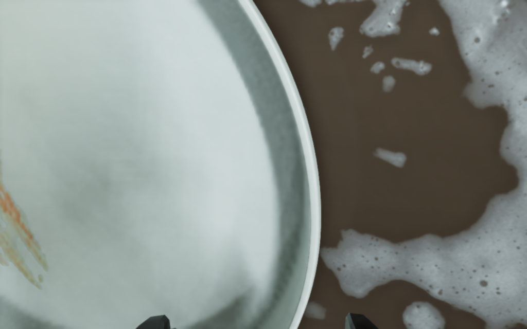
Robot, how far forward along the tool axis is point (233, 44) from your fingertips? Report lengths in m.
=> 0.071 m
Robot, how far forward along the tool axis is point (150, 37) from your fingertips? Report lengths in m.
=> 0.081 m
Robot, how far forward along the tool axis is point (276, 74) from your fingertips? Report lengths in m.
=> 0.063 m
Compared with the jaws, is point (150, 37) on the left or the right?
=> left
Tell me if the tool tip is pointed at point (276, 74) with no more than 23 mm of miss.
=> nope
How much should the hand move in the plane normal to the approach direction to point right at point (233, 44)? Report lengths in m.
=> left by 0.007 m; up by 0.040 m
